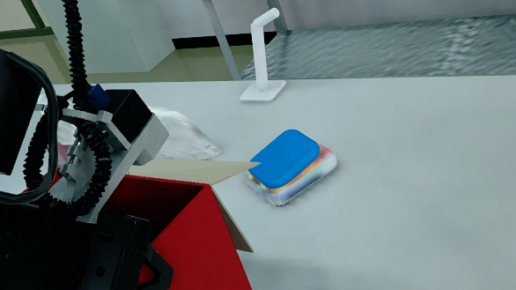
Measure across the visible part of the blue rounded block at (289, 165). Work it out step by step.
Real size ~ 11.3 cm
Edge pixels: (258, 192), (317, 142)
Size in the image = sqrt((317 - 258)**2 + (192 - 142)**2) = 77 px
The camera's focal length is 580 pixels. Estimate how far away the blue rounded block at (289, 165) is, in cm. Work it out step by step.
Distance = focal length * real size / size in the image = 580 * 11.3 / 77 = 85.1 cm
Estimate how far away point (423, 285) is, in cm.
64.4
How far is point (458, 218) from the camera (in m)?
0.714
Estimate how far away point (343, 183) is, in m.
0.837
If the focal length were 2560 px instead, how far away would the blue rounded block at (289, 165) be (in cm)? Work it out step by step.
Distance = focal length * real size / size in the image = 2560 * 11.3 / 77 = 375.7 cm
